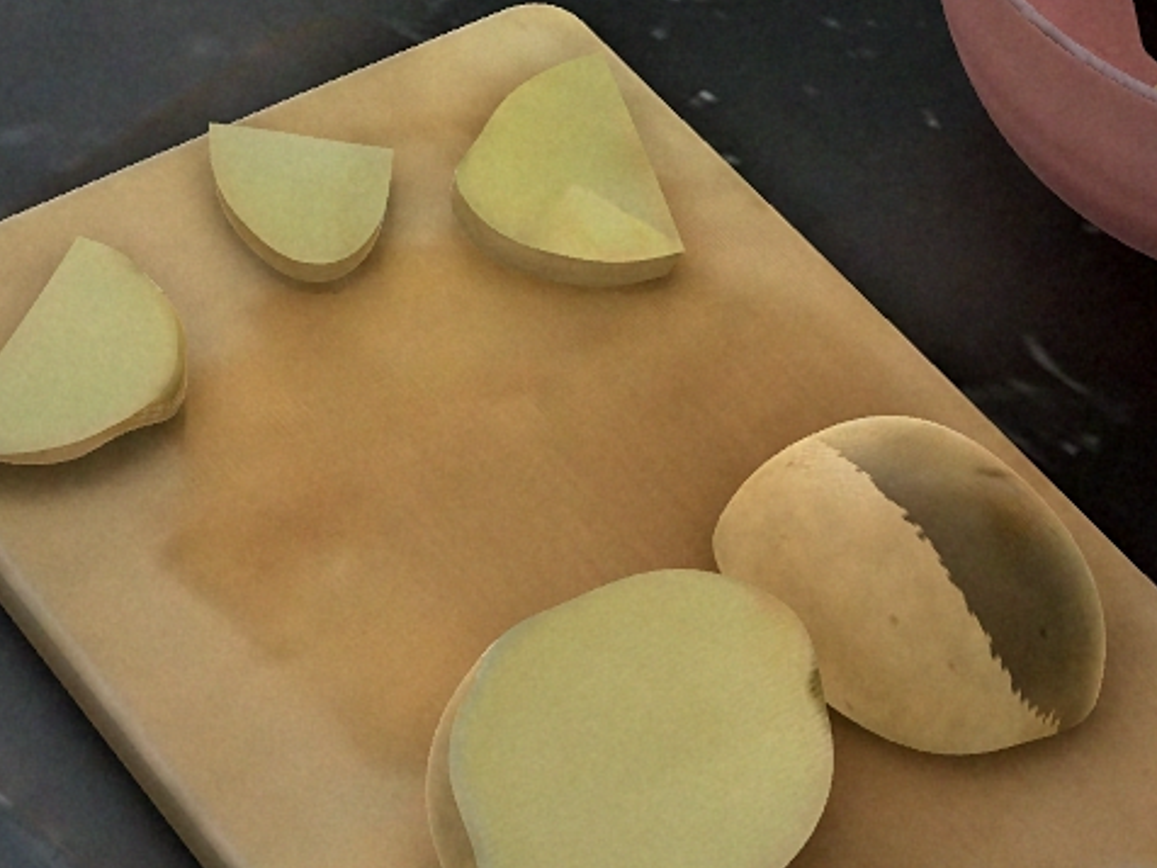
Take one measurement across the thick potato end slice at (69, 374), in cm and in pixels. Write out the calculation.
Real size ≈ 2.8 cm
Edge pixels: (12, 335), (143, 425)
Size in pixels = √((143 - 12)² + (425 - 335)²) = 159 px
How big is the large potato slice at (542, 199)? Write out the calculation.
Real size ≈ 3.8 cm
Edge pixels: (464, 233), (646, 155)
Size in pixels = √((646 - 464)² + (233 - 155)²) = 198 px
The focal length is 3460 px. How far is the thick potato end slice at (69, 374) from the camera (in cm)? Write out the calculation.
Distance = focal length × real size / size in pixels = 3460 × 2.8 / 159 = 60.9 cm
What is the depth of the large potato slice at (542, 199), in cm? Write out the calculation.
Distance = focal length × real size / size in pixels = 3460 × 3.8 / 198 = 66.4 cm
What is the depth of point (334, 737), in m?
0.551
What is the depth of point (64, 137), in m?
0.647
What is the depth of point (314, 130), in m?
0.644
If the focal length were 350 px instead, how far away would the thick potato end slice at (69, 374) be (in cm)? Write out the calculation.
Distance = focal length × real size / size in pixels = 350 × 2.8 / 159 = 6.2 cm
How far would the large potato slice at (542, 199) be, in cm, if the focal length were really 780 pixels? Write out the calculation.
Distance = focal length × real size / size in pixels = 780 × 3.8 / 198 = 15.0 cm
